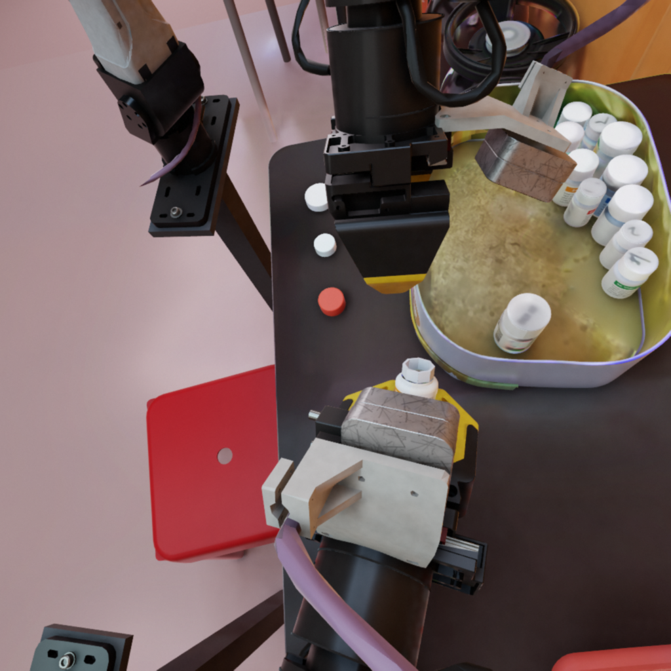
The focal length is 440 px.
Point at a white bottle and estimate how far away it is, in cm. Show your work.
Pixel: (500, 331)
Endpoints: (496, 324), (528, 348)
Apparent size = √((528 − 496)² + (348 − 324)²) = 40 px
Real size ≈ 3.6 cm
Distance = focal length × real size / apparent size = 440 × 3.6 / 40 = 39.6 cm
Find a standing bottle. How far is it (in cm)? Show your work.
Pixel: (635, 268)
Endpoints: (607, 294), (651, 251)
Apparent size = √((651 − 607)² + (294 − 251)²) = 62 px
Real size ≈ 5.3 cm
Distance = focal length × real size / apparent size = 440 × 5.3 / 62 = 37.6 cm
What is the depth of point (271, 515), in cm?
15.3
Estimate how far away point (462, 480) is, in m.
0.209
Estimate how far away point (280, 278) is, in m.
0.490
